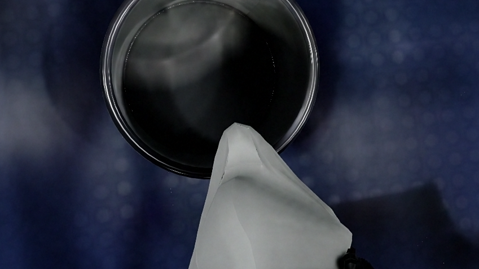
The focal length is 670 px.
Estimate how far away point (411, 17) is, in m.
1.040
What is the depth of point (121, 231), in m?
0.950
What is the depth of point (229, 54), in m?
0.989
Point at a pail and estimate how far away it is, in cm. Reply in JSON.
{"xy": [217, 56], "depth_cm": 98.7}
